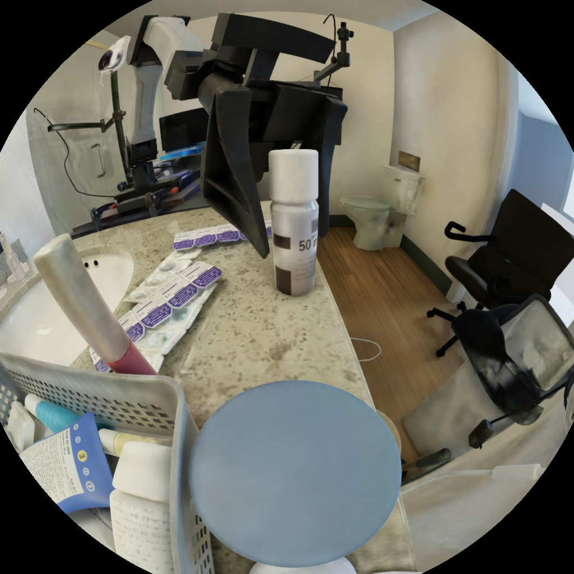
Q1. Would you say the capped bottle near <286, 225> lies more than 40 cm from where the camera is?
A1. nope

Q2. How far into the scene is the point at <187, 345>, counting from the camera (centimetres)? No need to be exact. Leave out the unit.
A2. 15

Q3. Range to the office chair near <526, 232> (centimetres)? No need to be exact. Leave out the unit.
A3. 65

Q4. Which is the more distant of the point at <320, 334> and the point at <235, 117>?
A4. point at <320, 334>

